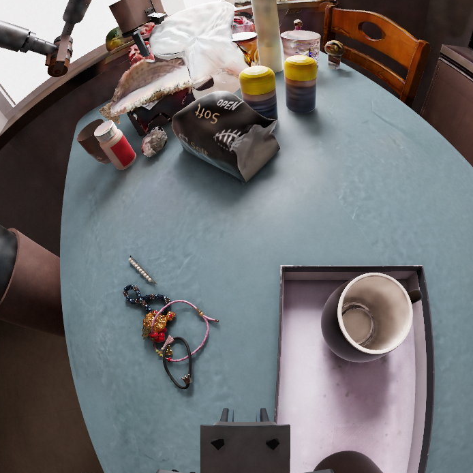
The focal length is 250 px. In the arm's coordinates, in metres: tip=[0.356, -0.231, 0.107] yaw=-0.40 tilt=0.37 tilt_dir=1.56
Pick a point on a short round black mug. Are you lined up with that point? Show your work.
Short round black mug: pixel (389, 320)
Going straight down, the gripper lands at: (258, 398)
Gap right in the image ≈ 0.147 m
Gap up in the image ≈ 0.074 m
Image right, in the arm's axes = (cos(yaw), sin(yaw)) = (cos(-0.40), sin(-0.40)) = (0.921, -0.389)
Image up, in the arm's axes = (-sin(yaw), cos(yaw)) = (0.389, 0.921)
Move = gap right × image right + gap up × image up = 0.147 × (0.921, -0.389) + 0.074 × (0.389, 0.921) = (0.164, 0.011) m
Target = tip + move = (0.356, -0.231) + (0.164, 0.011) = (0.520, -0.220) m
Length of the move = √(0.164² + 0.011²) = 0.164 m
Lined up (within 0.02 m)? 0.164 ≥ 0.02, so no
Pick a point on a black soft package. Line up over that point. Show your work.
Black soft package: pixel (233, 135)
Going straight down, the gripper lands at: (258, 398)
Gap right in the image ≈ -0.020 m
Gap up in the image ≈ 0.322 m
Image right, in the arm's axes = (cos(yaw), sin(yaw)) = (cos(-0.40), sin(-0.40)) = (0.921, -0.389)
Image up, in the arm's axes = (-sin(yaw), cos(yaw)) = (0.389, 0.921)
Move = gap right × image right + gap up × image up = -0.020 × (0.921, -0.389) + 0.322 × (0.389, 0.921) = (0.107, 0.304) m
Target = tip + move = (0.356, -0.231) + (0.107, 0.304) = (0.463, 0.073) m
Length of the move = √(0.107² + 0.304²) = 0.322 m
Already lined up (within 0.02 m)? 0.322 ≥ 0.02, so no
